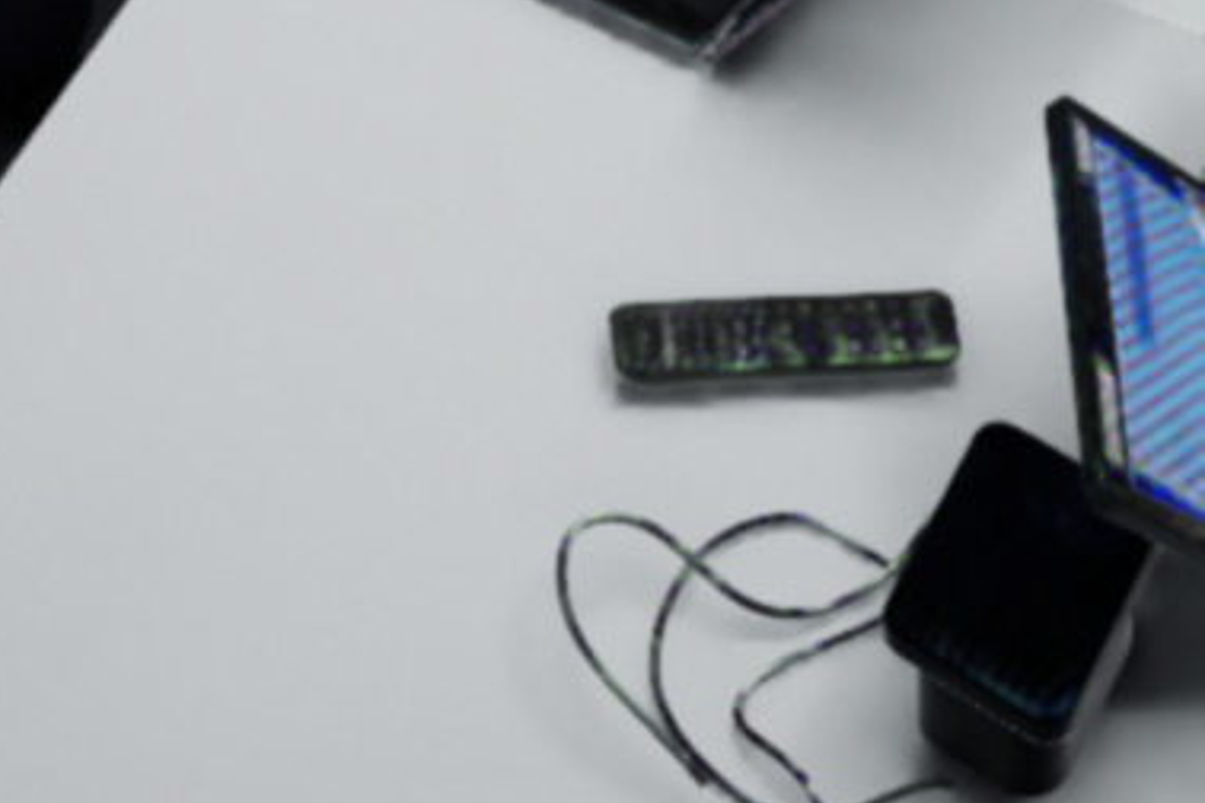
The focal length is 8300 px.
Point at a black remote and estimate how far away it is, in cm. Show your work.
Location: (859, 320)
Edge pixels: (612, 347), (955, 329)
Size in pixels = sqrt((955 - 612)**2 + (347 - 329)**2) = 343 px
True size ~ 17.6 cm
Depth = focal length * true size / size in pixels = 8300 * 17.6 / 343 = 425.9 cm
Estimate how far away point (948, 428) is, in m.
4.231
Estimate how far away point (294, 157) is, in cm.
436.0
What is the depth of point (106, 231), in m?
4.330
